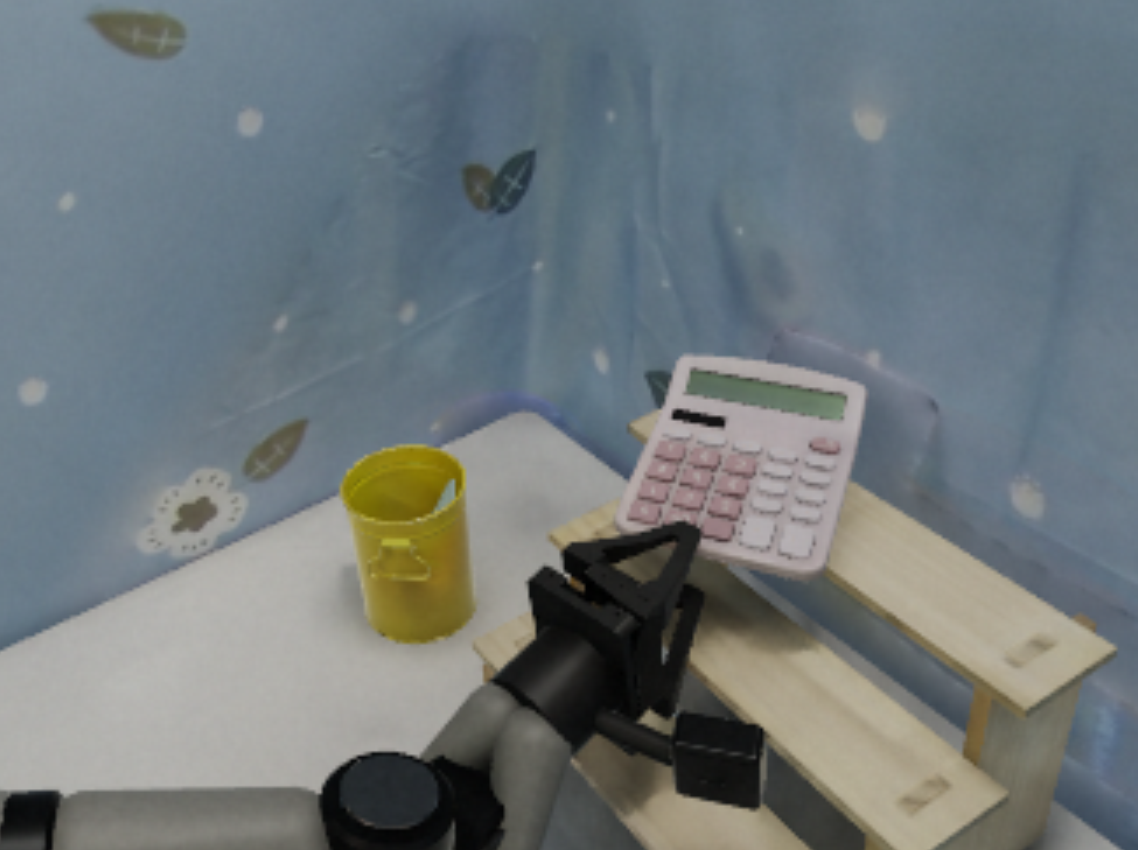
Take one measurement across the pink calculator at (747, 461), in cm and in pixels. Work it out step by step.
Real size ≈ 12.0 cm
Edges: (651, 436), (847, 487)
Apparent size = √((847 − 651)² + (487 − 436)²) = 203 px
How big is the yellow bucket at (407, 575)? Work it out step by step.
Real size ≈ 14.7 cm
Edges: (399, 447), (417, 642)
Apparent size = √((417 − 399)² + (642 − 447)²) = 196 px
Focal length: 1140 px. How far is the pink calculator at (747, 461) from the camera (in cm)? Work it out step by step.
Depth = focal length × real size ÷ apparent size = 1140 × 12.0 ÷ 203 = 67.4 cm
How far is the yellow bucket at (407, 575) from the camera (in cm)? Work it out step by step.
Depth = focal length × real size ÷ apparent size = 1140 × 14.7 ÷ 196 = 85.5 cm
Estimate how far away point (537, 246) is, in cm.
101.0
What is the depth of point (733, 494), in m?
0.68
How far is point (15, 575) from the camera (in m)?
0.90
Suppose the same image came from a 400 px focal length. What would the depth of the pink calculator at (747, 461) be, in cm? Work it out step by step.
Depth = focal length × real size ÷ apparent size = 400 × 12.0 ÷ 203 = 23.6 cm
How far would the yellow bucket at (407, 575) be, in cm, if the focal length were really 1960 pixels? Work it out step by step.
Depth = focal length × real size ÷ apparent size = 1960 × 14.7 ÷ 196 = 147.0 cm
